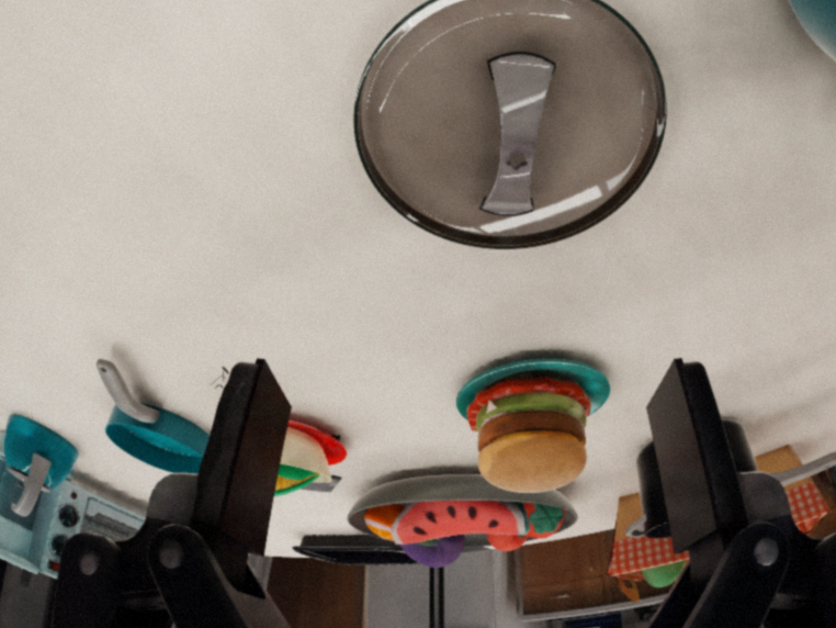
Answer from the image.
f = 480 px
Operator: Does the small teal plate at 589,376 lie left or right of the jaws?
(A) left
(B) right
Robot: B
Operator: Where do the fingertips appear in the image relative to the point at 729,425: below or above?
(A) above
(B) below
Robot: A
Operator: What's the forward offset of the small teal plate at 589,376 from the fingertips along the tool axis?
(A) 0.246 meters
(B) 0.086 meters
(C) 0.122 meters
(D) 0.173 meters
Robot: B
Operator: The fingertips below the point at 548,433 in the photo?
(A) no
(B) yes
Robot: A
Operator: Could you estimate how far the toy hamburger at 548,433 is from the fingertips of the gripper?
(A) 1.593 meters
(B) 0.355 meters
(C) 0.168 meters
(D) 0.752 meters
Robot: C
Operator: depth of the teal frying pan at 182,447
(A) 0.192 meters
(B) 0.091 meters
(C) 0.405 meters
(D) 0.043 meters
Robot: C
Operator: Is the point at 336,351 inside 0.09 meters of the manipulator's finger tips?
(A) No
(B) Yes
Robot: A
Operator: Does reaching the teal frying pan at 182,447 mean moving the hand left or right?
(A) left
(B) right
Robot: A
